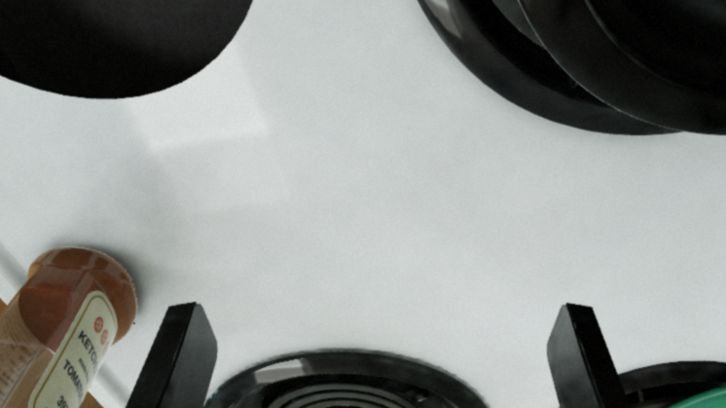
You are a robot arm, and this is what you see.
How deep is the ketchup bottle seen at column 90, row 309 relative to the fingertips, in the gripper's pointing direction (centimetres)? 8 cm
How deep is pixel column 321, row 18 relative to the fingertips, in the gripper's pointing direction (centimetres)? 13 cm
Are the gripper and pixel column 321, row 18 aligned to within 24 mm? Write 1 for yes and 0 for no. 0
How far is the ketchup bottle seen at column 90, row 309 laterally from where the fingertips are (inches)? 6 in left
